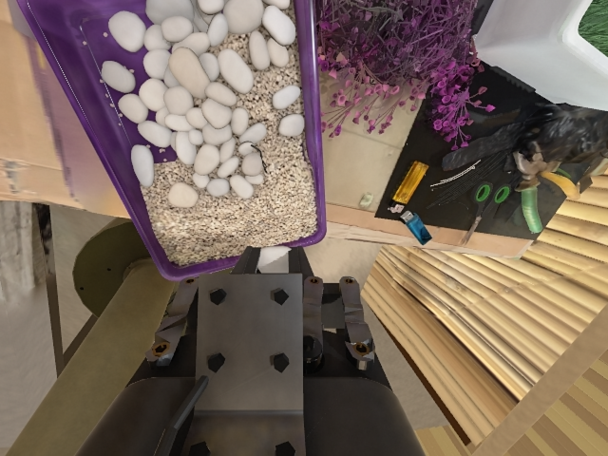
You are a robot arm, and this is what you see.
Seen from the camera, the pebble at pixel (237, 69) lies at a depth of 221 mm.
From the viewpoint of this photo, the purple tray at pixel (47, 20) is 165 mm away.
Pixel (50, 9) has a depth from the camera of 169 mm.
